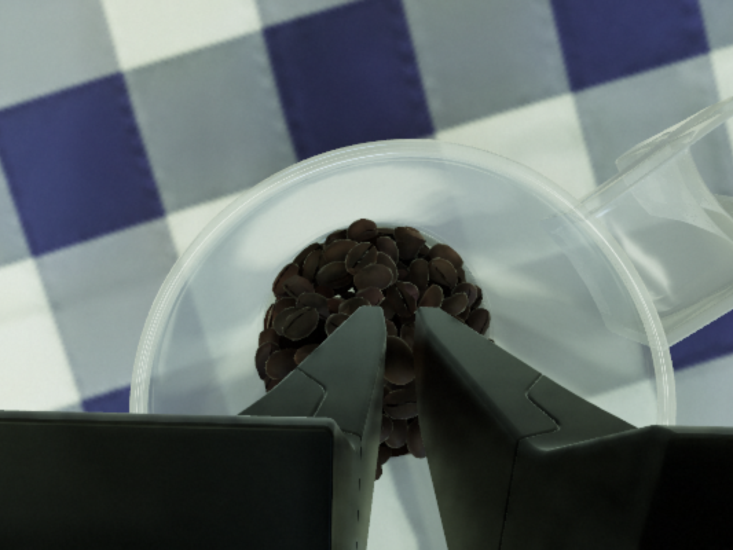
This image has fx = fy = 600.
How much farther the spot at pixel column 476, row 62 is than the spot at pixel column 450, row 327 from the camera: 7.6 centimeters.
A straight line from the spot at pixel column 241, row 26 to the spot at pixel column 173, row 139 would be 3.8 centimeters long.
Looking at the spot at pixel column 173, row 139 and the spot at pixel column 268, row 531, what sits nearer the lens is the spot at pixel column 268, row 531.
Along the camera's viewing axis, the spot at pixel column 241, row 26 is 17.0 centimeters out.
